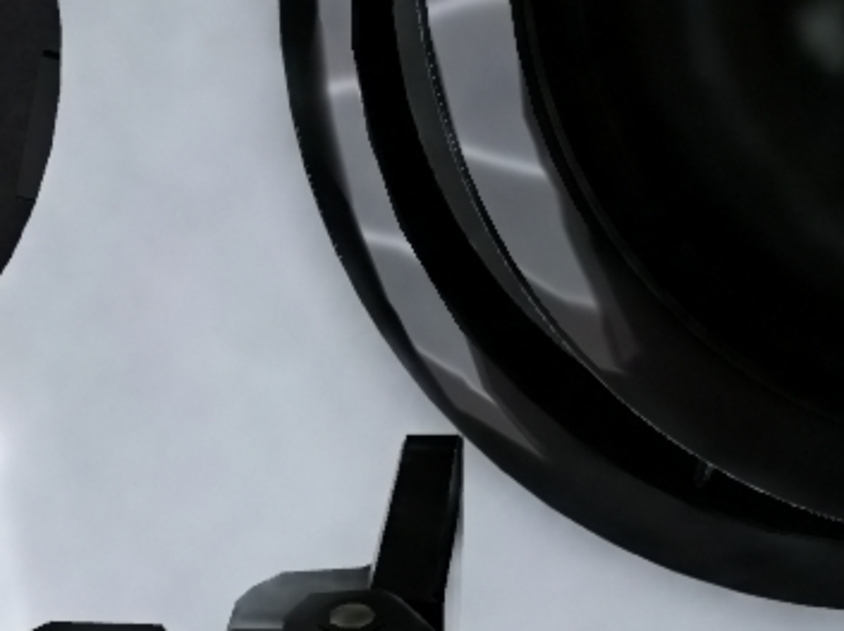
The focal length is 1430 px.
**What vertical offset, in the gripper frame, lies between pixel <668, 77> and the gripper's approach axis?**
0.033 meters up

**fingertips to pixel <658, 354> under 0.08 meters?**
Yes

**how far is pixel <668, 77> in front of gripper along the direction its pointing**
0.090 meters

**how far sideways is pixel <668, 77> from the tool tip**
0.003 meters left

